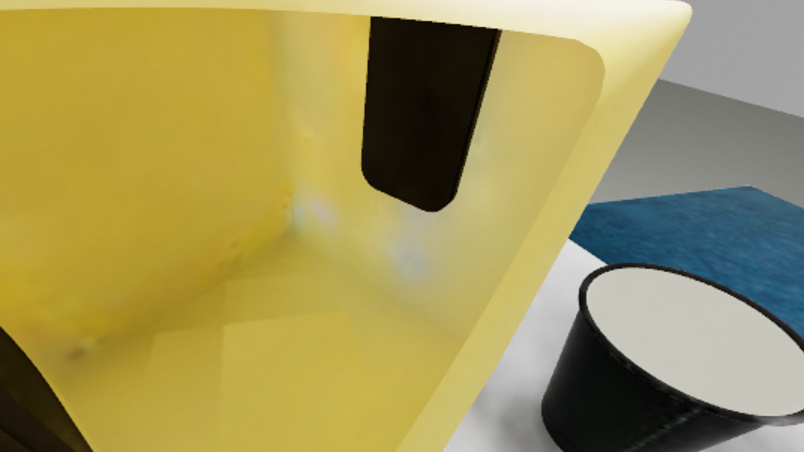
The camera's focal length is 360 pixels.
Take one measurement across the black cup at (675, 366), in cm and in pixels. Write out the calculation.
Physical size ≈ 8.9 cm
Edges: (642, 263), (702, 450)
Size in pixels = √((702 − 642)² + (450 − 263)²) = 196 px
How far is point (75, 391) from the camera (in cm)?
7.6
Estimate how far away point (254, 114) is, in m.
0.084
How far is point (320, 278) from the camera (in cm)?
10.5
